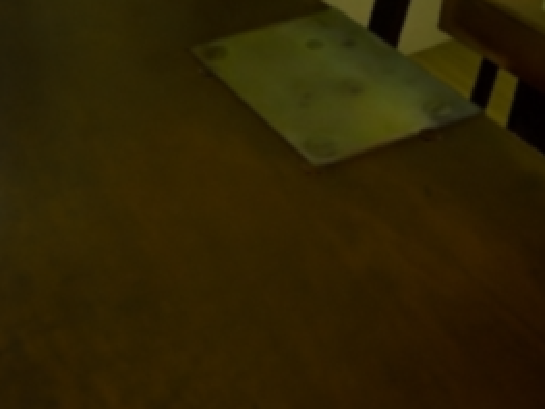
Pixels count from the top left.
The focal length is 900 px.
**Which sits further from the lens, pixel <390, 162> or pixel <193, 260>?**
pixel <390, 162>

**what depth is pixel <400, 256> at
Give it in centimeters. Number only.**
24.4

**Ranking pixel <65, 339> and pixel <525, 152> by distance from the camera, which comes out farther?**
pixel <525, 152>

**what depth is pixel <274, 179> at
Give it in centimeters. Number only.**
26.6

